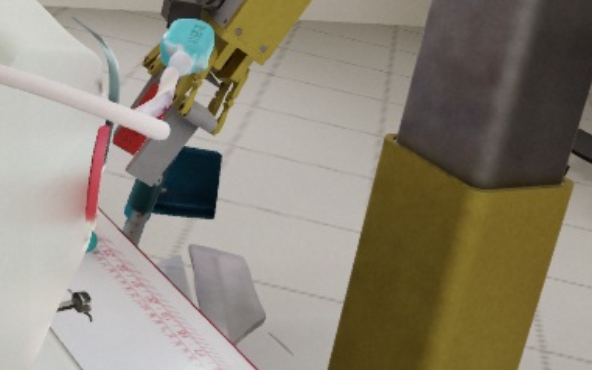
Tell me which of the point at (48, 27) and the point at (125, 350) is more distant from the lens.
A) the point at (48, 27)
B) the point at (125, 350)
B)
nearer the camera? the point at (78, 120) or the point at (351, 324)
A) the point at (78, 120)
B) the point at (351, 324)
A)
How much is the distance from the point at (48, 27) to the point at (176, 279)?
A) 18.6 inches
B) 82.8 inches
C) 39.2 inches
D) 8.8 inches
C)
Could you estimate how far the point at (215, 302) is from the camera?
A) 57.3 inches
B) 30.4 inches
A)
